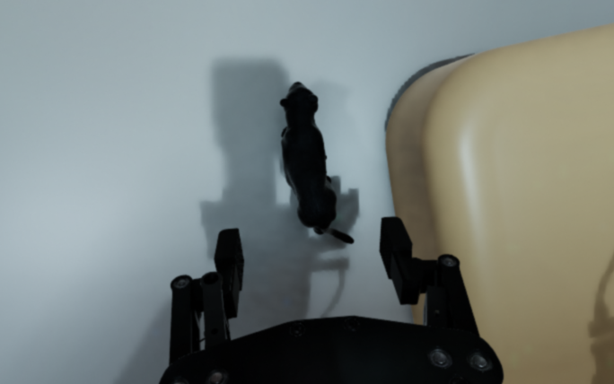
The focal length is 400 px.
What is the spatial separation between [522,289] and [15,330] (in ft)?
1.067

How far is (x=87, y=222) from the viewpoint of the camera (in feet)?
0.897

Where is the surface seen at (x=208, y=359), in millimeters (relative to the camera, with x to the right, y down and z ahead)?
(-27, 46, 111)

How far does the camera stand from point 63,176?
269mm

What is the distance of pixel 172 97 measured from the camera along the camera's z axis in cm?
26.6

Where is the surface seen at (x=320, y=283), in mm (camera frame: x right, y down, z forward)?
(9, 65, 285)

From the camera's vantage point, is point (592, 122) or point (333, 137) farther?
point (333, 137)

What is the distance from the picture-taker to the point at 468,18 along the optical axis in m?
0.268

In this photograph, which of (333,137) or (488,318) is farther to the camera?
(333,137)

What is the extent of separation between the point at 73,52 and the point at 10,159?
0.271ft

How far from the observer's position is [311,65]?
267 mm

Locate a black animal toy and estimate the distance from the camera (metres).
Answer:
(318, 207), 0.226 metres

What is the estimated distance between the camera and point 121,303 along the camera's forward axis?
0.281 metres

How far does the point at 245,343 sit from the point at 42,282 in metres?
0.232

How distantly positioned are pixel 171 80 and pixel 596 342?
0.291m

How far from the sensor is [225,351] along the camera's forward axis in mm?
113

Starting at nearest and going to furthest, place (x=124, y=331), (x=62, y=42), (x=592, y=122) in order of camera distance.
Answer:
(x=592, y=122) < (x=62, y=42) < (x=124, y=331)

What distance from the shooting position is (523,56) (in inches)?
7.73
